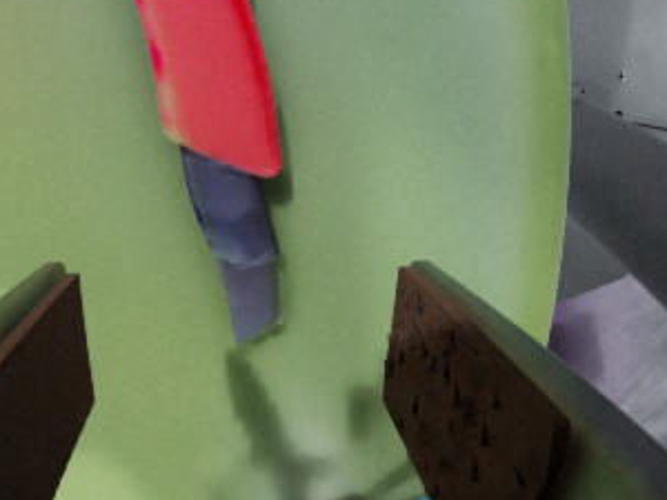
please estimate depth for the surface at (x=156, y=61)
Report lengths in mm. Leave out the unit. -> 116
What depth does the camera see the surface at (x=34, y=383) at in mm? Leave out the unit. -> 53
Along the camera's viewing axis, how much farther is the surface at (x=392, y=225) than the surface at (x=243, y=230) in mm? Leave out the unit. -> 25
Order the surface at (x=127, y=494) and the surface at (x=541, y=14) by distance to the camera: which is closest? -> surface at (x=541, y=14)
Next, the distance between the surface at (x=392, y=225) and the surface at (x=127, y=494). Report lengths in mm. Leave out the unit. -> 184
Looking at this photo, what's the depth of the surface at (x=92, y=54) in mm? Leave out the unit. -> 123
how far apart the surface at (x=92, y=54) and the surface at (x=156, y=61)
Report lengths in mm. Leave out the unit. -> 25
